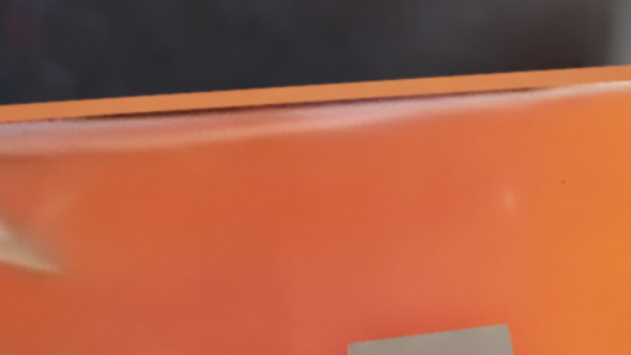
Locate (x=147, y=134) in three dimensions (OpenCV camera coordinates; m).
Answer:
(-0.022, -0.006, 0.127)

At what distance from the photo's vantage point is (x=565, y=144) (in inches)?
5.05

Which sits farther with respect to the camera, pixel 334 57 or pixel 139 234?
pixel 334 57

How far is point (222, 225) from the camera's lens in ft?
0.439

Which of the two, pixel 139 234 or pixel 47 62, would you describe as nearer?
pixel 139 234

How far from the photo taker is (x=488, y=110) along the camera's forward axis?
0.126 metres

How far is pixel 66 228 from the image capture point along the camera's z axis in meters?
0.134

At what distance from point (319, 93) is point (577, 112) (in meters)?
0.034

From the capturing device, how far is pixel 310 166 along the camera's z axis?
13.0cm

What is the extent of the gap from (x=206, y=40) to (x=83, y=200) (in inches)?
4.53

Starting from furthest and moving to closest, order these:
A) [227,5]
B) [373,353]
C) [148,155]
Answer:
1. [227,5]
2. [148,155]
3. [373,353]

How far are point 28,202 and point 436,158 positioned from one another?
55 millimetres

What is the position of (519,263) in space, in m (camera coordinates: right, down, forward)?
(0.029, 0.012, 0.138)

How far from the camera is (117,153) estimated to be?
12.8 centimetres

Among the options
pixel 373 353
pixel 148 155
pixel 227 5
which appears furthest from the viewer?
pixel 227 5

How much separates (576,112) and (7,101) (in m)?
0.166

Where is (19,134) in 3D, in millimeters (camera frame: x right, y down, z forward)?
(-38, -6, 127)

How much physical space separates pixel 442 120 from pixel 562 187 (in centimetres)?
2.0

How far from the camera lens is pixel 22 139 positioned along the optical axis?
12.7 centimetres

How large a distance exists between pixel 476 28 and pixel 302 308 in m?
0.121

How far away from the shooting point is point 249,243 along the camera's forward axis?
135 mm

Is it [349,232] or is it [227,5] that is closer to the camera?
[349,232]

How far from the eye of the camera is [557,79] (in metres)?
0.126
